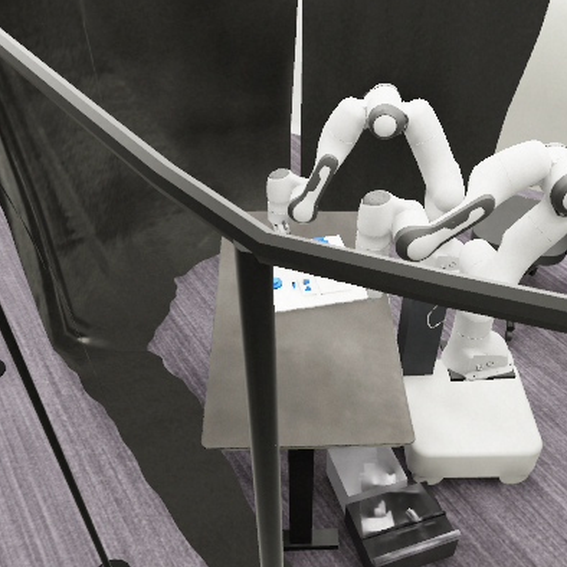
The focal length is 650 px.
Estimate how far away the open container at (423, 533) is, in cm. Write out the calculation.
True span ~ 35.4 cm
Opposite edges: (354, 545), (445, 514)
Span in pixels = sqrt((445 - 354)**2 + (545 - 514)**2) = 96 px
Depth = focal length * true span / span in pixels = 650 * 35.4 / 96 = 239.7 cm
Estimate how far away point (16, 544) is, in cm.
237.8
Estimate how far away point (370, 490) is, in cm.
240.9
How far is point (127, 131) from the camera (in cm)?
45.7
